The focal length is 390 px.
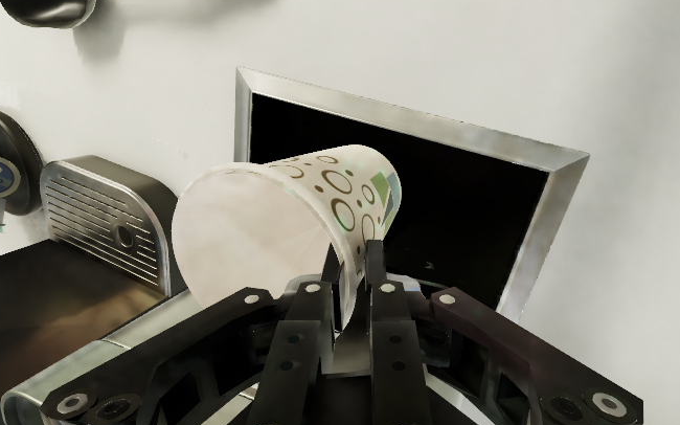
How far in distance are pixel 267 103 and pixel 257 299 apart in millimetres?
287

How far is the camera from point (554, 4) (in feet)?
0.75

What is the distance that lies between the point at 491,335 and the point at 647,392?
0.28 m

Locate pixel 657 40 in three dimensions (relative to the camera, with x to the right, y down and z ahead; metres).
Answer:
(0.183, -0.099, 0.210)

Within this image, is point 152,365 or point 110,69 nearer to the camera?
point 152,365

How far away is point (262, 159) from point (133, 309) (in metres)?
0.21

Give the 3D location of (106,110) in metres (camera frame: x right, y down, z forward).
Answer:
(-0.253, -0.111, 0.447)

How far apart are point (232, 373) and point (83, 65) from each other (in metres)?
0.45

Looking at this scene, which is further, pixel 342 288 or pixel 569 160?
pixel 569 160

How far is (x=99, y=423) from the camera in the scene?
8.0 cm

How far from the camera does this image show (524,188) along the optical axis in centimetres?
39.3

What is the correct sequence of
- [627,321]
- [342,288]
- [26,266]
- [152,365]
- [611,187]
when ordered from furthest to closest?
1. [26,266]
2. [627,321]
3. [611,187]
4. [342,288]
5. [152,365]

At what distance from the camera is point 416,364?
8.5 cm

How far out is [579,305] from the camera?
27.6 centimetres

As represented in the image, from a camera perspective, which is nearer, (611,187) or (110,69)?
(611,187)

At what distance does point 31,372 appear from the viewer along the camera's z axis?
1.111ft

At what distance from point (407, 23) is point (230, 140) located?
0.20 m

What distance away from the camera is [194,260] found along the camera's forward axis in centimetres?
18.8

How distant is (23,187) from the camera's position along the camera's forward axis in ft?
1.77

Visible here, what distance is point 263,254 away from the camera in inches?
8.69

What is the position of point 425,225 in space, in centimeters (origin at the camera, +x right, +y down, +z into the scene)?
(10.6, 1.7, 46.5)

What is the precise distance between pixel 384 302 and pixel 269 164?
8.2cm

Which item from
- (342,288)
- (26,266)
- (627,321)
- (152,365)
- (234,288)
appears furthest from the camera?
(26,266)
